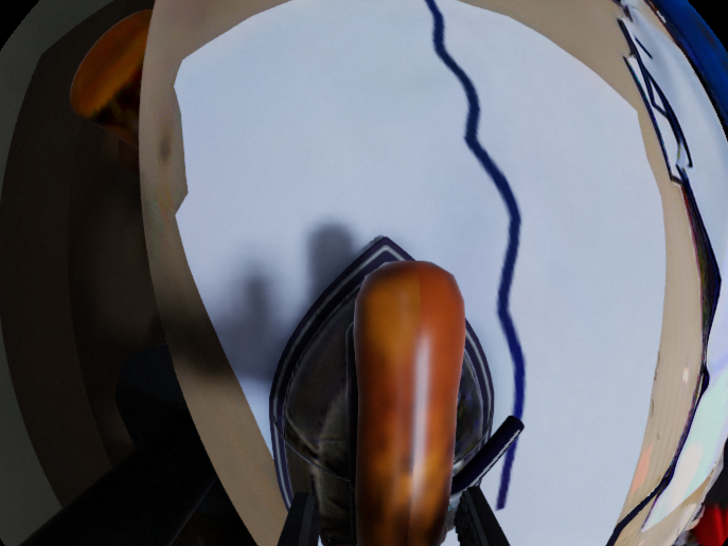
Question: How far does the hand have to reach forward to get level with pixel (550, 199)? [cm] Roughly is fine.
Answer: 11 cm

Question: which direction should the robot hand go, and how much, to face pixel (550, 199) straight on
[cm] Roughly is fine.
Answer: Right: 12 cm / up: 13 cm

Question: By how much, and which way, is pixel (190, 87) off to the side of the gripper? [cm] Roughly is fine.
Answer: Left: 15 cm

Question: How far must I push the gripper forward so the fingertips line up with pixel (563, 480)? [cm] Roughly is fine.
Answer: 8 cm

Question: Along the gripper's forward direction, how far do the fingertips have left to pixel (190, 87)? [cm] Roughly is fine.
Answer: 12 cm

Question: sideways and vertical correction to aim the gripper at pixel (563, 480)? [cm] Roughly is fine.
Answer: Right: 17 cm / down: 11 cm

